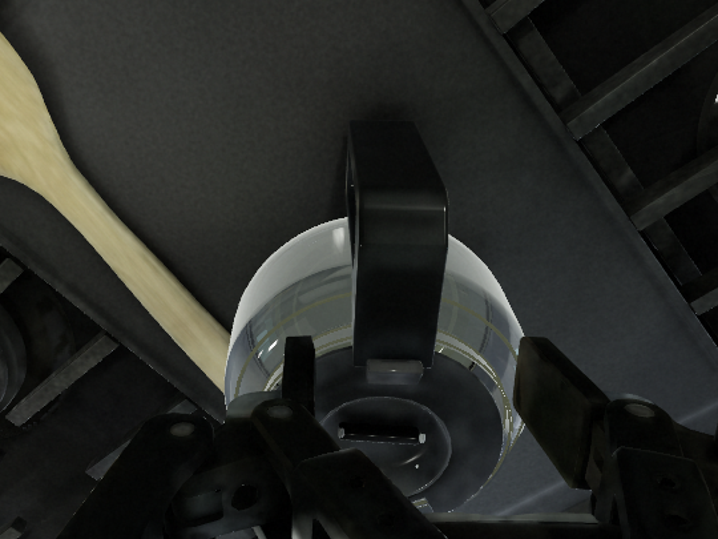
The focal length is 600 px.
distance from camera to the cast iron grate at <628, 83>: 0.255m.
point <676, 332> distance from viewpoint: 0.325m.
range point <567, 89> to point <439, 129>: 0.064m.
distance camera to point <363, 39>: 0.244m.
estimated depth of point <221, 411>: 0.334m.
